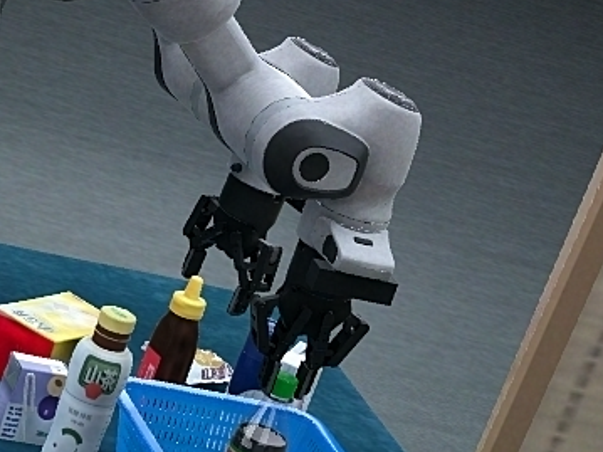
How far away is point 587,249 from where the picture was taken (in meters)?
2.928

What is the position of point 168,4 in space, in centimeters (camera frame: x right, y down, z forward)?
(-12.8, -21.4, 351.8)

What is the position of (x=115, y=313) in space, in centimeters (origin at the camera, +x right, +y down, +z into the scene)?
(-20.0, 9.4, 389.4)

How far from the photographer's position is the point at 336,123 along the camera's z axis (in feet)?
12.047

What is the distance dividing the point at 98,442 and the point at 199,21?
598mm

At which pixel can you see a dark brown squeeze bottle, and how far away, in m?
(165, 341), 4.233 m

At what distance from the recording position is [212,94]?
3.739m

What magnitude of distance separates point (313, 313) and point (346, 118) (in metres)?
0.230

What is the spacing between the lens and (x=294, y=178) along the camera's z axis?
3.657 metres

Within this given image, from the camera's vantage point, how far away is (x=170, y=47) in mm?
4315

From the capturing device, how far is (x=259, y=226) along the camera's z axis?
171.78 inches

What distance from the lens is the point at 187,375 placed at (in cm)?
425.5

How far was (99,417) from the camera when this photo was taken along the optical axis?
12.822ft
